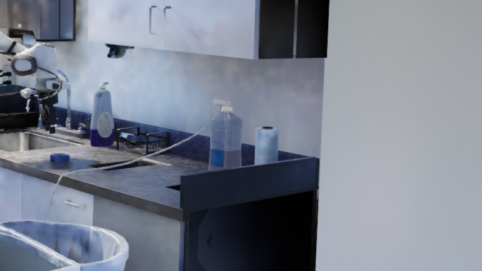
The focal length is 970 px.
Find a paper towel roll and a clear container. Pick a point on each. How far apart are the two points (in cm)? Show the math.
Paper towel roll: at (267, 137), depth ≈ 336.0 cm
Clear container: at (229, 136), depth ≈ 355.6 cm
Difference across the image ≈ 13.5 cm
Depth difference = 355.6 - 336.0 = 19.6 cm
Distance = √(difference across the image² + depth difference²) = √(13.5² + 19.6²) = 23.8 cm
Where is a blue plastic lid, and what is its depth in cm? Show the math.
Location: (63, 157)
Edges: (50, 158), (69, 158)
Size in pixels = 69 - 50 = 19 px
Physical size ≈ 7.3 cm
Distance = focal length · physical size / size in pixels = 970 · 7.3 / 19 = 372.7 cm
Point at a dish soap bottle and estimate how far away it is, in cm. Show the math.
Location: (99, 137)
Edges: (102, 88), (102, 146)
Size in pixels = 146 - 88 = 58 px
Physical size ≈ 24.5 cm
Distance = focal length · physical size / size in pixels = 970 · 24.5 / 58 = 409.7 cm
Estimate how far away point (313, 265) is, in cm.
344.8
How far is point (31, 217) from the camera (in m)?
3.65
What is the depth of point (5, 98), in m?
4.47
